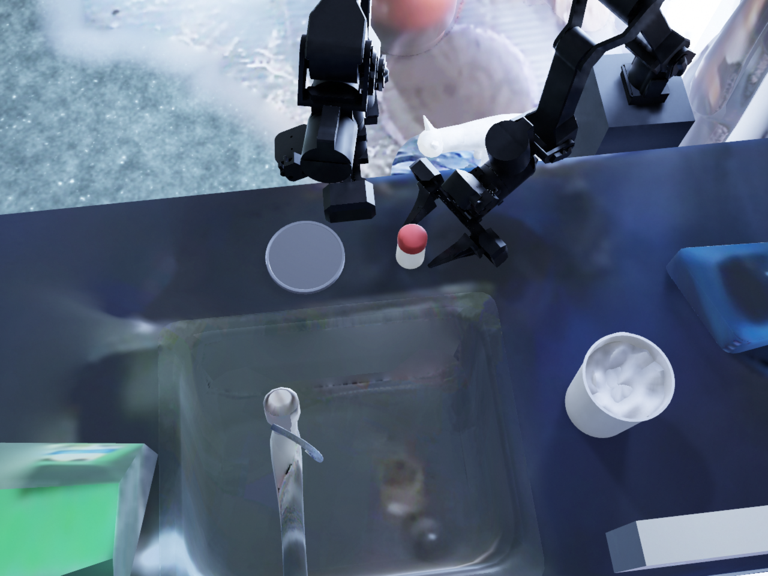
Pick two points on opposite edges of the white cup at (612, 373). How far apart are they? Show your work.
True size: about 10.9 cm
Opposite edges: (597, 340), (635, 424)
Size in pixels = sqrt((635 - 597)^2 + (424 - 340)^2) = 92 px
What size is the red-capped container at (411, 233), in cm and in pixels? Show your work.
True size: about 4.3 cm
Opposite edges: (412, 223), (412, 254)
Size in pixels = 254 - 223 = 31 px
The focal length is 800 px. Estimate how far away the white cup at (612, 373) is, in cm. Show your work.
Distance from the camera = focal length * true size / size in pixels = 800 * 10.9 / 92 = 94.8 cm
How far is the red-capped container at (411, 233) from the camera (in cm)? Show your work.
Distance from the camera = focal length * true size / size in pixels = 800 * 4.3 / 31 = 111.0 cm
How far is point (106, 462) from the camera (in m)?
0.88
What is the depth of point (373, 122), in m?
1.23
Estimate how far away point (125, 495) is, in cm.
84.0
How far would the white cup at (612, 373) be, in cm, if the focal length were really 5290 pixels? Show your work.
Distance from the camera = focal length * true size / size in pixels = 5290 * 10.9 / 92 = 626.8 cm
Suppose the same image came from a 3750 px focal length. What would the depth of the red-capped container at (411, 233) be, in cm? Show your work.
Distance from the camera = focal length * true size / size in pixels = 3750 * 4.3 / 31 = 520.2 cm
